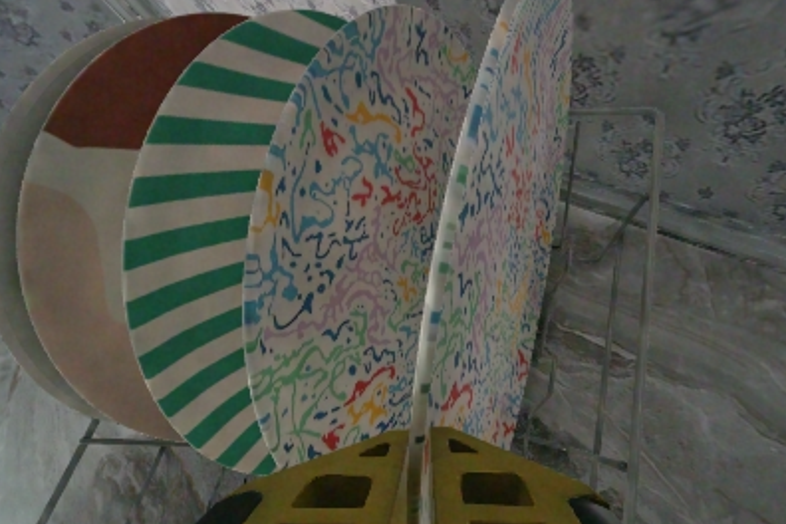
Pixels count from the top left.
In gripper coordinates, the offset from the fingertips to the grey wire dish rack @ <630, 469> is 8.7 centimeters right, 7.0 centimeters down and 5.7 centimeters forward.
